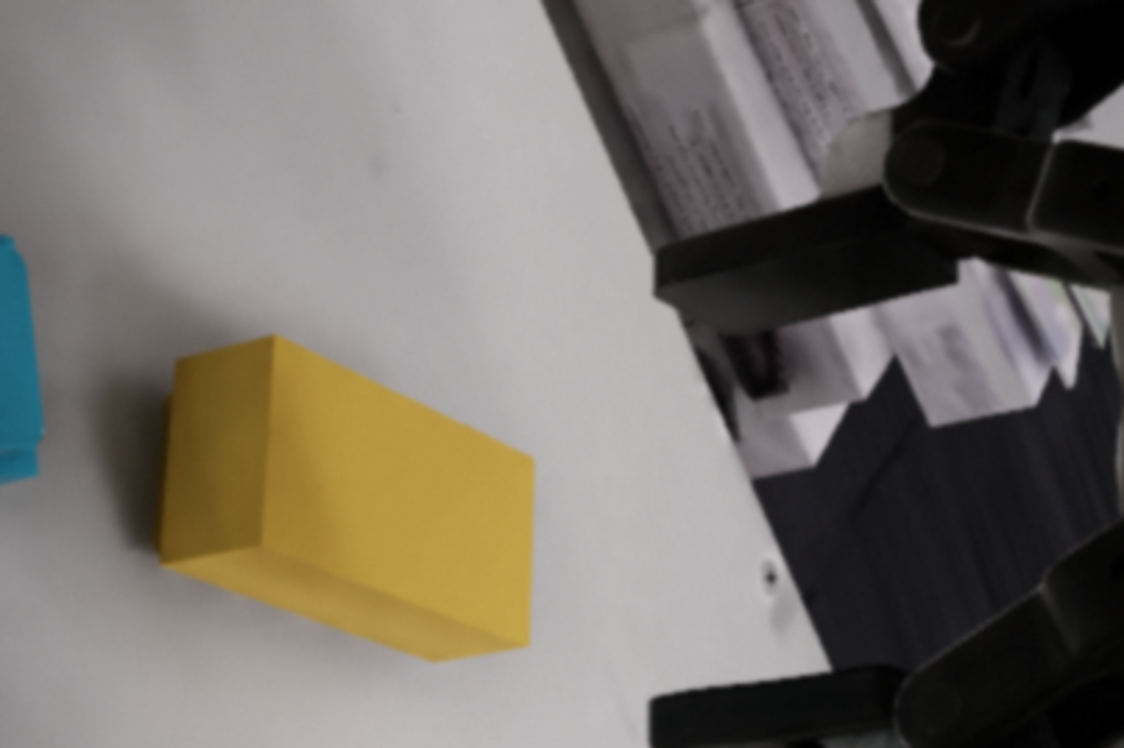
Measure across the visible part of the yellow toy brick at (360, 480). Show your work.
Actual span ~ 3.7 cm
Endpoints: (311, 619), (393, 390)
Span in the image = sqrt((393 - 311)**2 + (619 - 390)**2) = 243 px
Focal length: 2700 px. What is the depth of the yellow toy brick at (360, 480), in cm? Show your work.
Depth = focal length * actual span / span in the image = 2700 * 3.7 / 243 = 41.1 cm
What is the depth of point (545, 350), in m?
0.493
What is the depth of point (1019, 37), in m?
0.347
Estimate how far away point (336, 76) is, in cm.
45.3
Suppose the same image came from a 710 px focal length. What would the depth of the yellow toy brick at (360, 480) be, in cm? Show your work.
Depth = focal length * actual span / span in the image = 710 * 3.7 / 243 = 10.8 cm
